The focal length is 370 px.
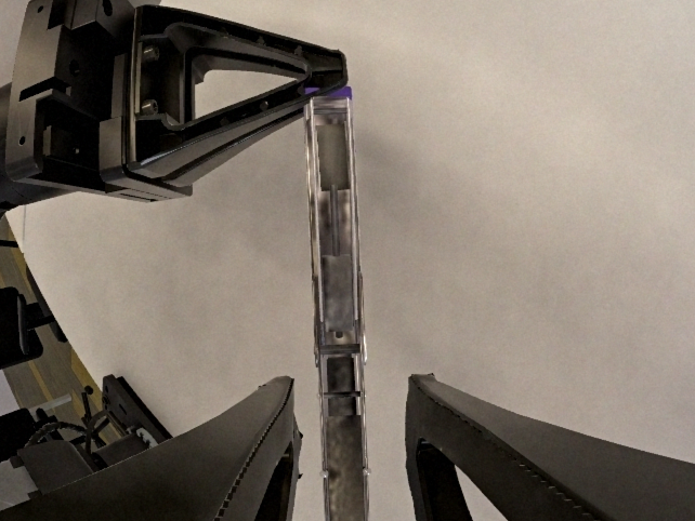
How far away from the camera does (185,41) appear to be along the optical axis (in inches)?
4.33

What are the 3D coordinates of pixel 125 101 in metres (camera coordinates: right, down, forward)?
(-0.070, -0.052, 0.096)

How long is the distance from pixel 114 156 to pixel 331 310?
8.5 centimetres

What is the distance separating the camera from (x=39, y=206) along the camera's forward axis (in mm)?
429

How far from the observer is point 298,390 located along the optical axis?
0.233m

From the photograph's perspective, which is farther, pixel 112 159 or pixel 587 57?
pixel 587 57

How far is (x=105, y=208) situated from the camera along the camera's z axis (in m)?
0.320

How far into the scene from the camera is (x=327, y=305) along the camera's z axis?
0.379ft

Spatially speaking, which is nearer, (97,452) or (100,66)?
(100,66)

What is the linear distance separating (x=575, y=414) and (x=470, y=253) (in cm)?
10.2

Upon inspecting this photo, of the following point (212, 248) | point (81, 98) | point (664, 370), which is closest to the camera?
point (81, 98)

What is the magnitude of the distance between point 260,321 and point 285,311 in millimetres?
23

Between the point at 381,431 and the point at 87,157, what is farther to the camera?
the point at 381,431

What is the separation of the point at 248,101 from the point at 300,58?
2.4 cm

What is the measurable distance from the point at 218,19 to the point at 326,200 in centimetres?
7.5

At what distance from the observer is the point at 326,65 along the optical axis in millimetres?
119

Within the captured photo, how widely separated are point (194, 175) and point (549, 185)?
6.04 inches

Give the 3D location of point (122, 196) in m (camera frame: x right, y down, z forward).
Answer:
(-0.093, -0.028, 0.135)

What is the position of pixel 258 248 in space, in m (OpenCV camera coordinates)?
(-0.057, -0.008, 0.232)

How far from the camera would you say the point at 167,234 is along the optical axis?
0.274 meters

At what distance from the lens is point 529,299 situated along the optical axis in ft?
0.535

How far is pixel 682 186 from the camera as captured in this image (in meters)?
0.121

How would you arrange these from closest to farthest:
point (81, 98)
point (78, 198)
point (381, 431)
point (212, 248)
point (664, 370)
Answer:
point (81, 98), point (664, 370), point (381, 431), point (212, 248), point (78, 198)
